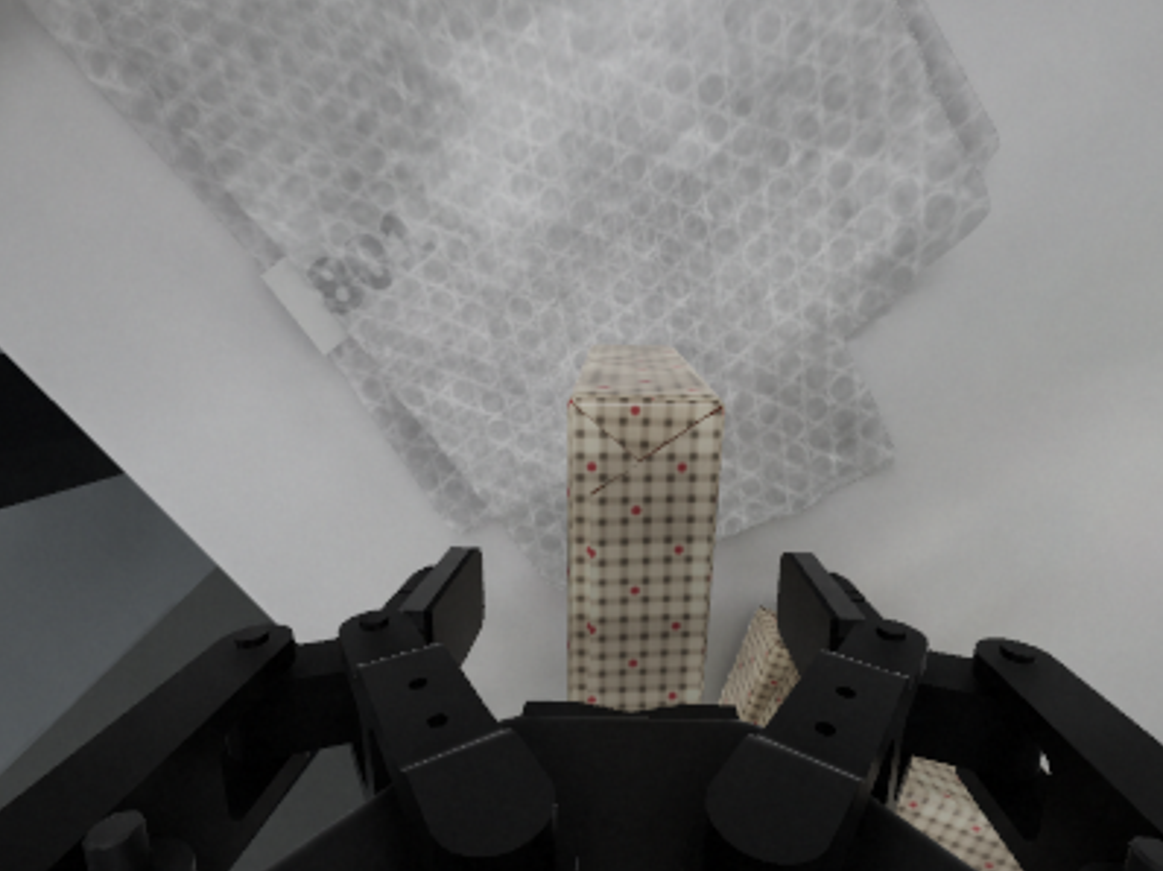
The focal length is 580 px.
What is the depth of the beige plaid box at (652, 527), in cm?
11.7
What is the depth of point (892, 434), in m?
0.225
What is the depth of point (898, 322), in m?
0.215
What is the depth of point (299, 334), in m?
0.223
